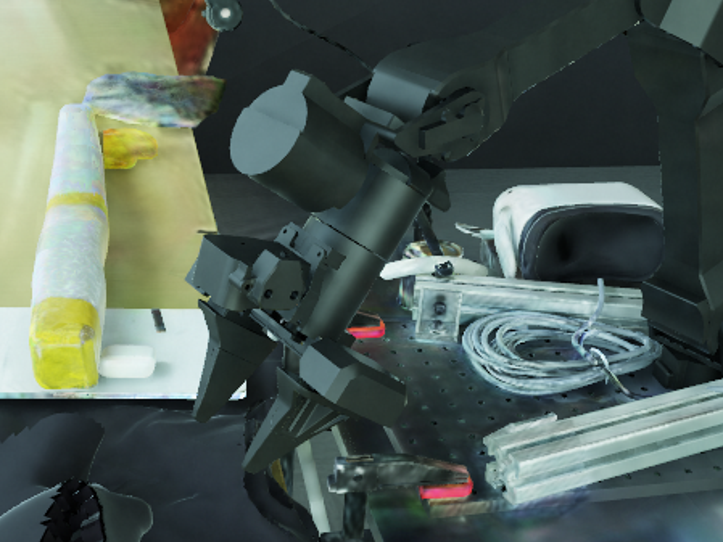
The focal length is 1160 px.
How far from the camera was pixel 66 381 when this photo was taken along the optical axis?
102.9 centimetres

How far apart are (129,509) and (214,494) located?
4.88 inches

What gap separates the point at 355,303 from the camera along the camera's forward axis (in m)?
0.721

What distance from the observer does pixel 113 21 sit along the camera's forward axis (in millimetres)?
2551

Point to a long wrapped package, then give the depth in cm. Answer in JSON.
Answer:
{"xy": [71, 285], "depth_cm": 111.2}

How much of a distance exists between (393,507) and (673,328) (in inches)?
11.90

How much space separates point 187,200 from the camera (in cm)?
157.4

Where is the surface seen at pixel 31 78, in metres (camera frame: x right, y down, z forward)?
(-0.603, -0.352, 2.099)

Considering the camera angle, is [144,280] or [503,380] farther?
[144,280]

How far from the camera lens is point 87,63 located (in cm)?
221.3

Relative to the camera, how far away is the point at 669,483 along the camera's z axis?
909mm

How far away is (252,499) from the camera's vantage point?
2.912ft

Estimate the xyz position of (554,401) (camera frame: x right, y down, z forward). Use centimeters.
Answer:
(16.8, 11.4, 101.6)

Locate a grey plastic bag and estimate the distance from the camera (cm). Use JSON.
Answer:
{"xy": [131, 89], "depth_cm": 197.5}

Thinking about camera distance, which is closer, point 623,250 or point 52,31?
point 623,250

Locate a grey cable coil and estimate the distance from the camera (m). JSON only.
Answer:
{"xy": [574, 381], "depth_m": 1.025}

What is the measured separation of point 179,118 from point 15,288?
0.655m

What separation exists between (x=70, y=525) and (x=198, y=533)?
0.170m

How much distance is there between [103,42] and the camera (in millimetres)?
2372

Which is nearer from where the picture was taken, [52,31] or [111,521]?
[111,521]
